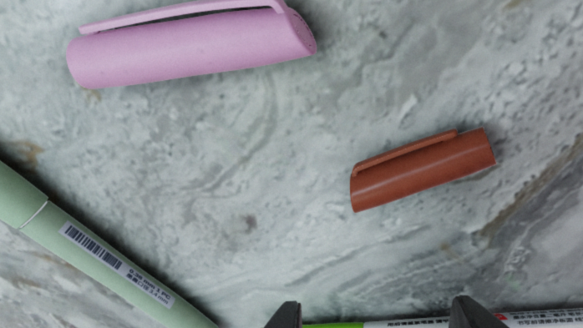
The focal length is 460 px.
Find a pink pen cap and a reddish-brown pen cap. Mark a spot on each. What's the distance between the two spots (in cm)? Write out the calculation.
Pink pen cap: at (128, 54), depth ≈ 10.8 cm
Reddish-brown pen cap: at (440, 164), depth ≈ 12.1 cm
Offset in the image plane ≈ 8.0 cm
Depth offset = 12.1 − 10.8 = 1.3 cm
Distance = √(offset in the image plane² + depth offset²) = √(8.0² + 1.3²) = 8.1 cm
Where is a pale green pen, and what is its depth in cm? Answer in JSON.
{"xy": [88, 247], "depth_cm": 15.3}
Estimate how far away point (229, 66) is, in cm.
10.8
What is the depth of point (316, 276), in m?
0.167
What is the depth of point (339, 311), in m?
0.177
